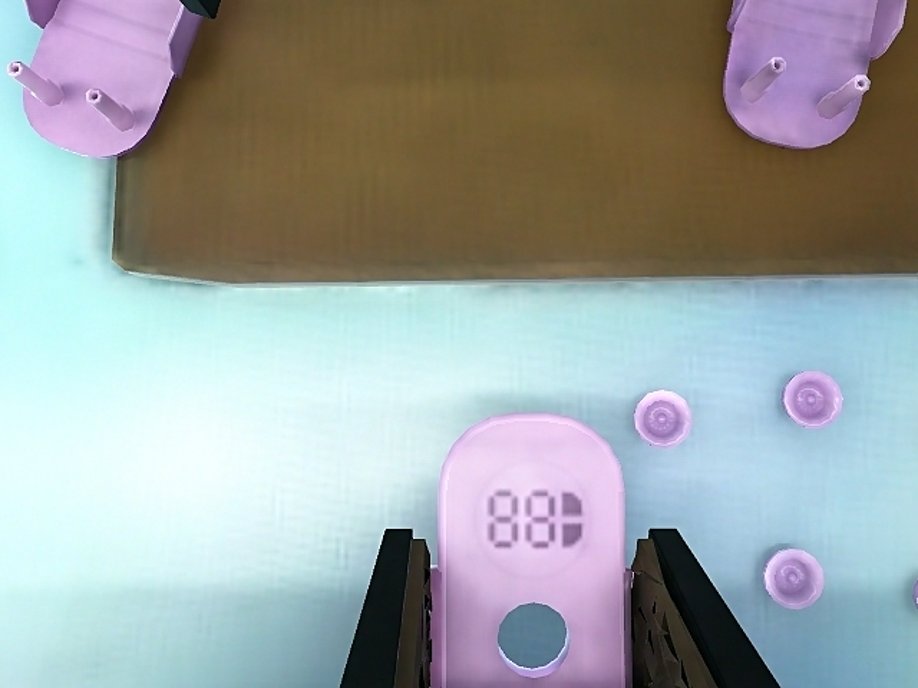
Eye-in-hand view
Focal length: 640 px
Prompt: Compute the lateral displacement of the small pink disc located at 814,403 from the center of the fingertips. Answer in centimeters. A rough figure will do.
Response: Right by 6 cm.

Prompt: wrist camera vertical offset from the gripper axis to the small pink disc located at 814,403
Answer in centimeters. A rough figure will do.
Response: Up by 2 cm.

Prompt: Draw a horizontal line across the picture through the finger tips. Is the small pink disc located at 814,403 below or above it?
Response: Above.

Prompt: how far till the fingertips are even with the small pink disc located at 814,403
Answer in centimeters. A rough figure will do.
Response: 4 cm.

